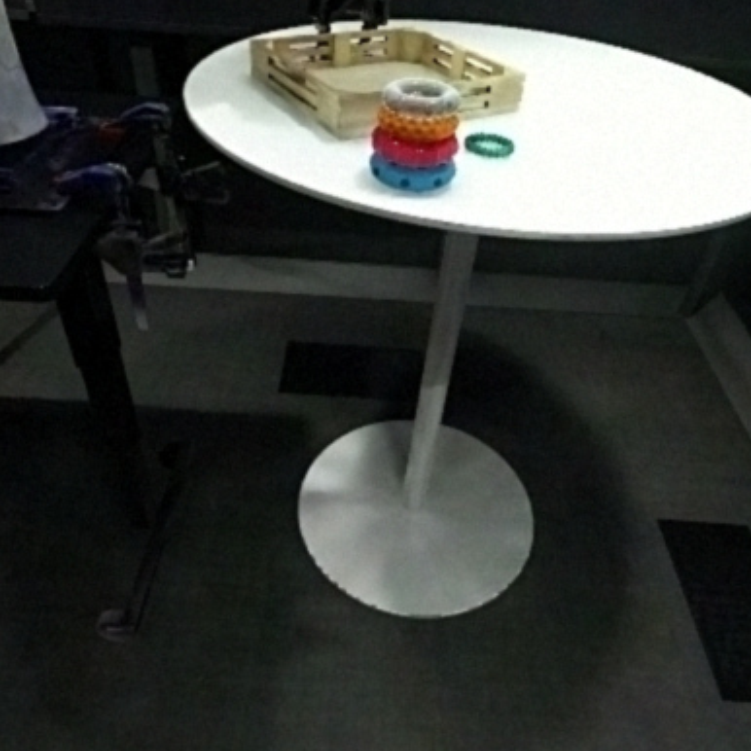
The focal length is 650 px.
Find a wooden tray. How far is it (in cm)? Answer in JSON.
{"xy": [355, 94], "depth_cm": 80.5}
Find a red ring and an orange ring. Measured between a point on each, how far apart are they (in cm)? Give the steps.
Red ring: pixel (413, 152), depth: about 68.6 cm
Orange ring: pixel (393, 129), depth: about 68.3 cm
Offset in the image plane: about 3.1 cm
Depth offset = 68.6 - 68.3 = 0.3 cm
Distance = sqrt(offset in the image plane^2 + depth offset^2) = sqrt(3.1^2 + 0.3^2) = 3.1 cm
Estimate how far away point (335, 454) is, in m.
1.794
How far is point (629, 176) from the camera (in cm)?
79.4
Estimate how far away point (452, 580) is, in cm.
151.1
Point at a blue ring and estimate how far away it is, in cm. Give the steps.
Position in the image: (386, 176)
Edges: (372, 170), (454, 176)
Size in the image = sqrt((454 - 372)^2 + (176 - 170)^2) = 82 px
Actual size: about 9.2 cm
Distance = focal length * actual size / size in the image = 650 * 9.2 / 82 = 72.9 cm
